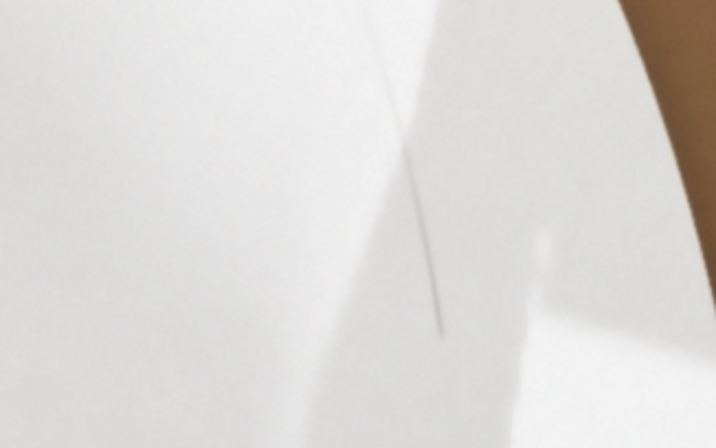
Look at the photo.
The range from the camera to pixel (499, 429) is 13.5 cm.
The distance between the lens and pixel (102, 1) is 17.5 cm.
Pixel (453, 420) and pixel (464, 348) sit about 1.0 cm from each other.
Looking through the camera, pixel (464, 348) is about 13.9 cm away.
